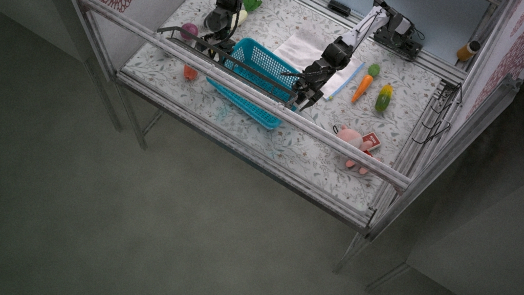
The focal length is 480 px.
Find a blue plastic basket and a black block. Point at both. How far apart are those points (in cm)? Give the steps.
Blue plastic basket: at (247, 49), depth ≈ 192.3 cm
Black block: at (331, 4), depth ≈ 208.8 cm
Gap across the image ≈ 42.9 cm
Depth gap = 208.8 − 192.3 = 16.5 cm
Straight-line distance = √(gap across the image² + depth gap²) = √(42.9² + 16.5²) = 46.0 cm
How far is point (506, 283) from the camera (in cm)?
140.0
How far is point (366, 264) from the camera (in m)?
2.400
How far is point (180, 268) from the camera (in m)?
2.348
